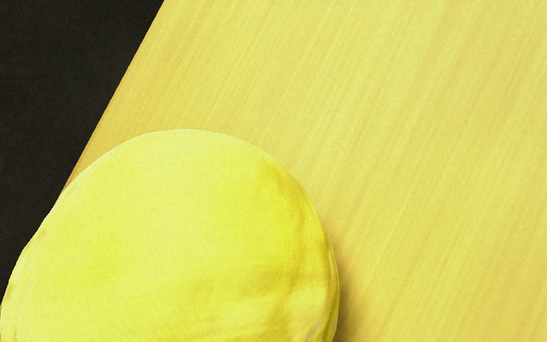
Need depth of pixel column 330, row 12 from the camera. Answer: Roughly 15.3 inches
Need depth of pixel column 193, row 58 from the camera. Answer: Roughly 16.7 inches
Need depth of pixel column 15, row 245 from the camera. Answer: Roughly 37.6 inches
